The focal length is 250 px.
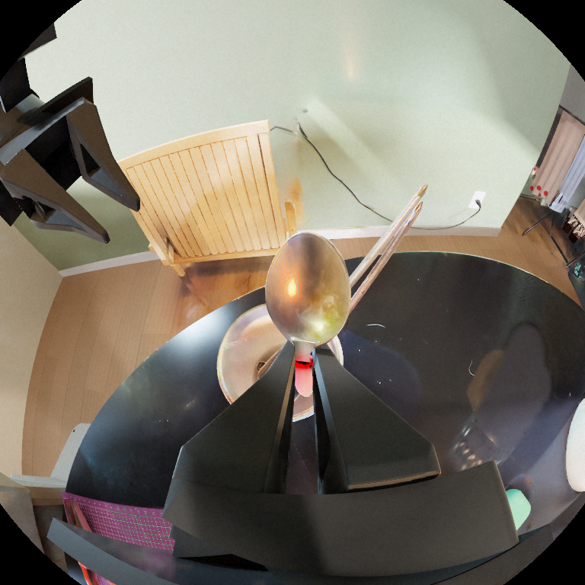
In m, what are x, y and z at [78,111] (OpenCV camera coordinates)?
(-0.125, -0.106, 0.078)

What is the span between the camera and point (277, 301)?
0.078m

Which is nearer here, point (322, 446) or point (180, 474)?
point (180, 474)

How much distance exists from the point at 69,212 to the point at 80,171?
73mm

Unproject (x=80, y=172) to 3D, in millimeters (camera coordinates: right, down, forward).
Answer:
(-162, -91, 124)

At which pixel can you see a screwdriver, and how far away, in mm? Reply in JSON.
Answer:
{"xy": [392, 229], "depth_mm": 109}

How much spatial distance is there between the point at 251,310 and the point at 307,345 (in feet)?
0.270

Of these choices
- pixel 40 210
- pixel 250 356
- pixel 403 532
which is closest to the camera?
pixel 403 532

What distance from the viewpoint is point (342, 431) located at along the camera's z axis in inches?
1.79

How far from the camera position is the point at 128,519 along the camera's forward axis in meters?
0.132

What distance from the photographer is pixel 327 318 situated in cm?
7.8

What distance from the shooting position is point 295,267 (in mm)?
69

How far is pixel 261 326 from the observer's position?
0.581 ft

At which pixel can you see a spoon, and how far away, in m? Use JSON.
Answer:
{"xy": [305, 308], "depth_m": 0.076}

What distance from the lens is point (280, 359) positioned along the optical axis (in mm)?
87

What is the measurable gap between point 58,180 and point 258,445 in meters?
0.201

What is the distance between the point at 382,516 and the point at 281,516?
18 millimetres

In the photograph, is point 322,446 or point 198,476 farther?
point 322,446

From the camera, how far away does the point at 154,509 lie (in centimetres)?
14.3
